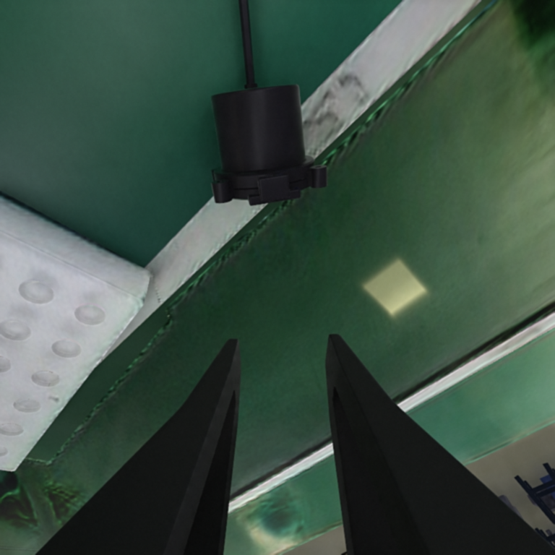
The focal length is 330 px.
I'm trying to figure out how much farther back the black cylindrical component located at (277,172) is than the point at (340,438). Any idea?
approximately 10.9 cm
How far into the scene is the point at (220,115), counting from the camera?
approximately 19.4 cm
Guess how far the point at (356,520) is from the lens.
approximately 7.7 cm
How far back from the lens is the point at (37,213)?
approximately 24.8 cm
